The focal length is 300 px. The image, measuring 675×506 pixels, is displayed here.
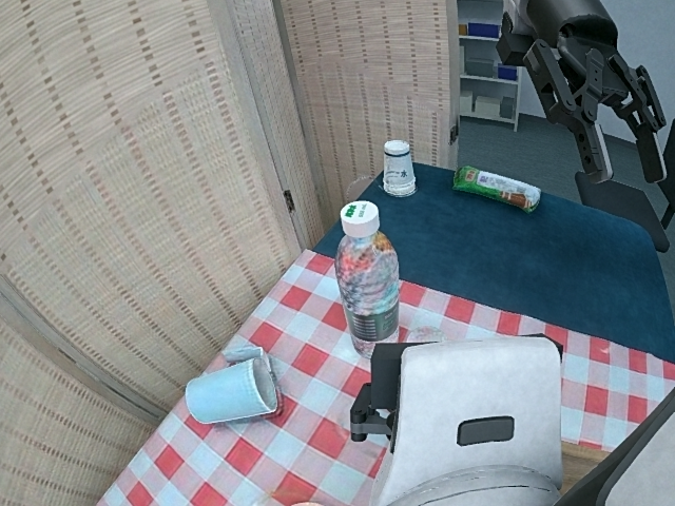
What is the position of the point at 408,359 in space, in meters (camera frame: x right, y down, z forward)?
(0.025, 0.038, 0.100)

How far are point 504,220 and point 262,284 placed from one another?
1.652ft

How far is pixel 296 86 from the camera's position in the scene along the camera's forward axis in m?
0.808

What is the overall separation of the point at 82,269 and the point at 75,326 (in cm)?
11.5

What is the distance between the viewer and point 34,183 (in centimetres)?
23.9

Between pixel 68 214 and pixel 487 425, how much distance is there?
0.484 metres

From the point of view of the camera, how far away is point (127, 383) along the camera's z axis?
0.469 m

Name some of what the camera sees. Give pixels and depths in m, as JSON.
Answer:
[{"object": "light blue mug", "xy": [243, 383], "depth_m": 0.308}, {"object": "bottle", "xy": [369, 268], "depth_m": 0.262}, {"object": "paper cup", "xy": [398, 149], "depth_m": 0.597}]

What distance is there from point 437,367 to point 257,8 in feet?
2.202

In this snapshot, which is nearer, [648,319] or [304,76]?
[648,319]

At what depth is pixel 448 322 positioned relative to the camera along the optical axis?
15.79 inches

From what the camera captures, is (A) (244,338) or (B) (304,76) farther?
(B) (304,76)

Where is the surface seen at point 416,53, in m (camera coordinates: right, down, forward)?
(0.195, -0.496, 0.611)

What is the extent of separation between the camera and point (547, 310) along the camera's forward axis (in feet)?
1.230

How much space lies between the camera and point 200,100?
0.345m

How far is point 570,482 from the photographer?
0.642 ft

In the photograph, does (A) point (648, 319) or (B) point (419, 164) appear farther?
(B) point (419, 164)

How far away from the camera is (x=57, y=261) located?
0.302 meters
